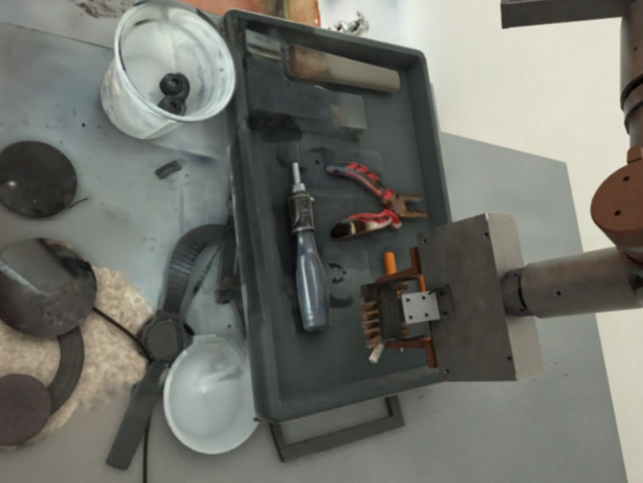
What is the distance between the white plastic cup near x=226, y=416 and the point at x=179, y=400, measured point to point?
A. 5.6 centimeters B. 10.2 centimeters C. 3.0 centimeters D. 18.8 centimeters
Answer: A.
What's the straight distance from the dark round disc near x=61, y=282 over to the black wristwatch near x=165, y=334?
A. 20.8 centimeters B. 2.9 centimeters C. 5.7 centimeters D. 10.9 centimeters
Answer: D.
In this photo, does the dark round disc near x=61, y=282 lie less than 100 centimeters from the point the shot was taken from?
A. Yes B. No
Answer: A.
In the actual world, the point at x=270, y=283 is how far from the screwdriver near x=313, y=317?
A. 1.2 centimeters B. 2.6 centimeters C. 0.6 centimeters D. 5.7 centimeters
Answer: D.
